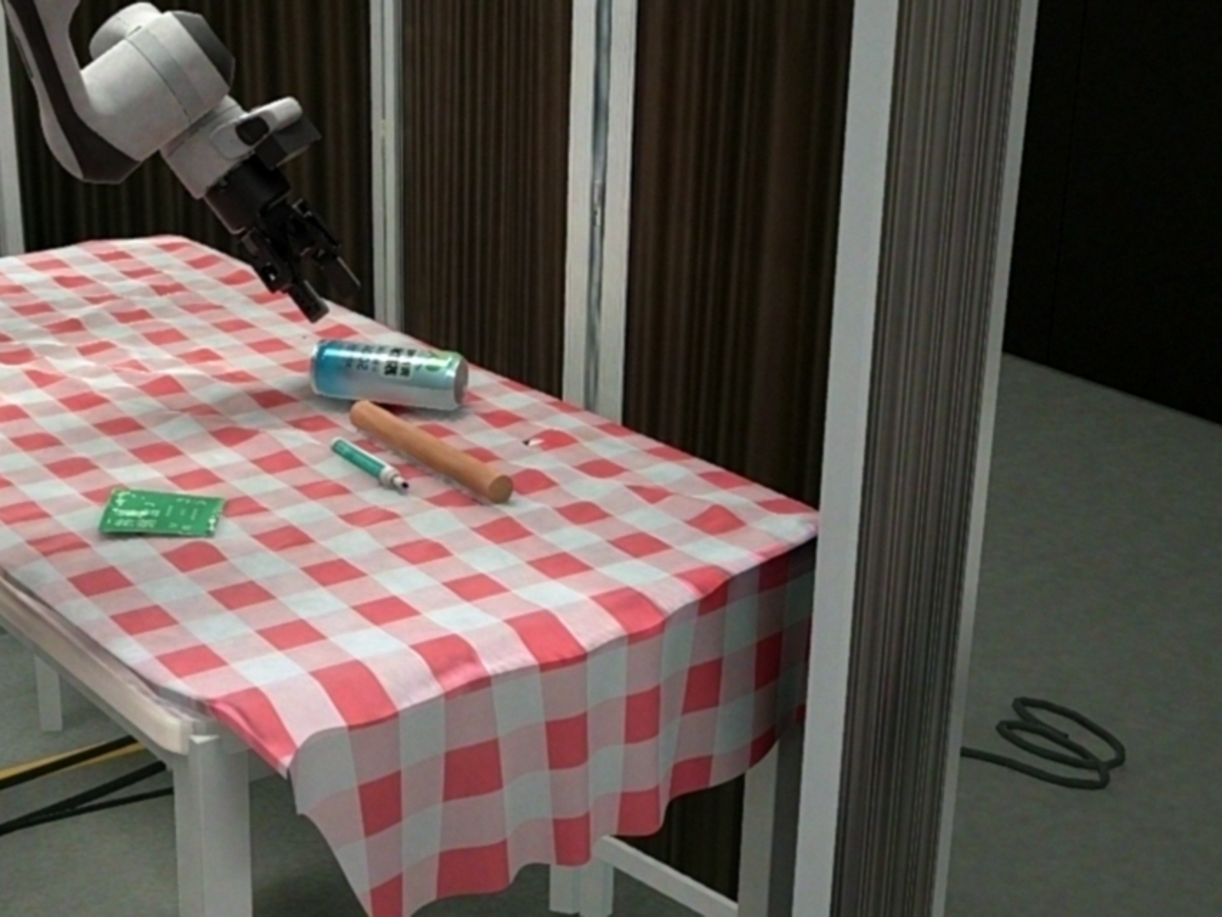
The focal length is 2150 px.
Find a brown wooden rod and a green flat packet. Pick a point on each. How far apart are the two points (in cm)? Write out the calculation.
Brown wooden rod: at (393, 429), depth ≈ 198.4 cm
Green flat packet: at (154, 509), depth ≈ 181.1 cm
Gap across the image ≈ 19.8 cm
Depth gap = 198.4 - 181.1 = 17.3 cm
Distance = √(gap across the image² + depth gap²) = √(19.8² + 17.3²) = 26.3 cm
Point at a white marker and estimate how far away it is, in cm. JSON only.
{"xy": [390, 474], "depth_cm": 189.7}
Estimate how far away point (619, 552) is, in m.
1.783
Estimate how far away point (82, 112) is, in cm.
189.8
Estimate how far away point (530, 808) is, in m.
1.662
